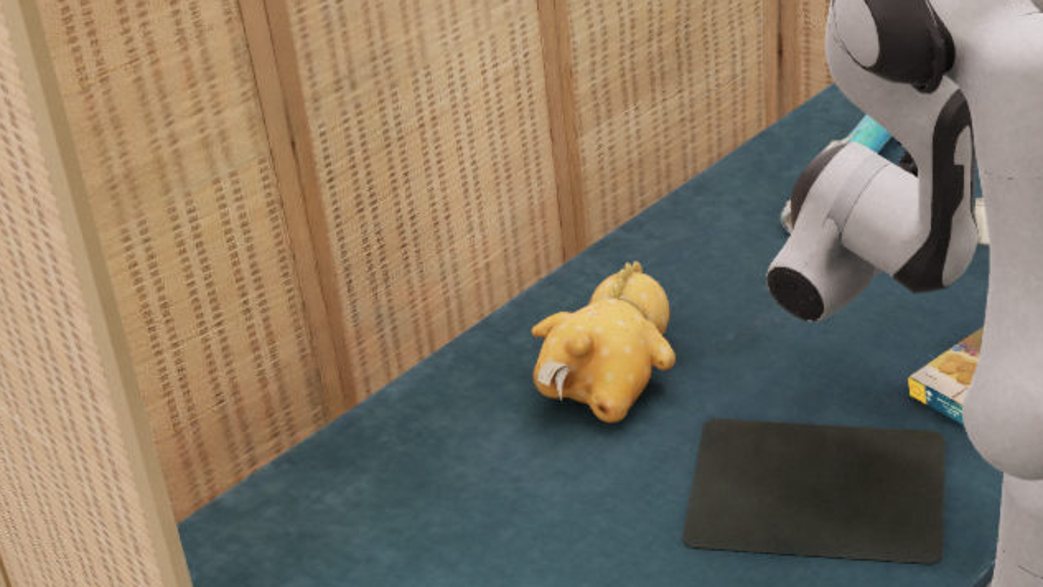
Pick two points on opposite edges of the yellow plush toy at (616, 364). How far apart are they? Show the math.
Real size: about 11.7 cm
Endpoints: (580, 310), (638, 395)
Apparent size = sqrt((638 - 580)^2 + (395 - 310)^2) = 103 px
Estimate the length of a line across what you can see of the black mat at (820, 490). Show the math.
Real size: about 26.2 cm
Endpoints: (692, 483), (943, 498)
Apparent size = sqrt((943 - 692)^2 + (498 - 483)^2) = 251 px
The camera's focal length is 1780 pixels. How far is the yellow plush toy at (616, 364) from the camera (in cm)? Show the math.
Distance from the camera = focal length * real size / apparent size = 1780 * 11.7 / 103 = 202.2 cm
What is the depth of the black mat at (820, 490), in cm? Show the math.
Distance from the camera = focal length * real size / apparent size = 1780 * 26.2 / 251 = 185.8 cm
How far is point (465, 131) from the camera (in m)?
2.434
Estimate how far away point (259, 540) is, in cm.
185.1
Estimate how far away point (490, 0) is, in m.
2.391
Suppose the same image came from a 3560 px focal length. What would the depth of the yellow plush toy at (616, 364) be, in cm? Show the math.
Distance from the camera = focal length * real size / apparent size = 3560 * 11.7 / 103 = 404.4 cm
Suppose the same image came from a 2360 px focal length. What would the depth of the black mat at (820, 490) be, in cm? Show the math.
Distance from the camera = focal length * real size / apparent size = 2360 * 26.2 / 251 = 246.3 cm
